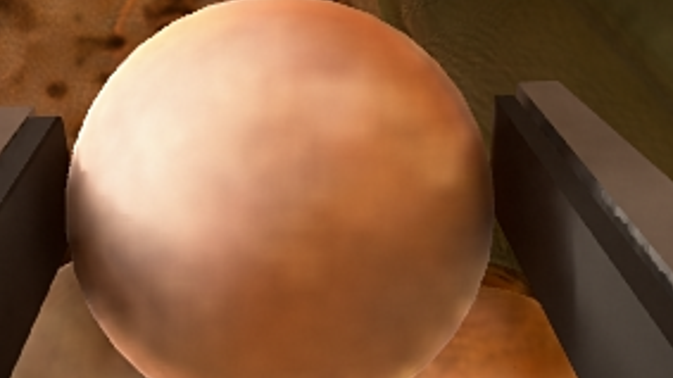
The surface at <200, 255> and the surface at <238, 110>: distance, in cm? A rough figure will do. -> 1 centimetre.
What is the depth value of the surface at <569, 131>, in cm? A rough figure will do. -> 7 centimetres.
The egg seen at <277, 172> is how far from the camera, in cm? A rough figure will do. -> 6 centimetres.
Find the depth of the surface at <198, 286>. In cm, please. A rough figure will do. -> 6 centimetres.
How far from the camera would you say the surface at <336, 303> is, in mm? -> 62 millimetres.
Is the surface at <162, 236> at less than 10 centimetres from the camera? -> Yes.
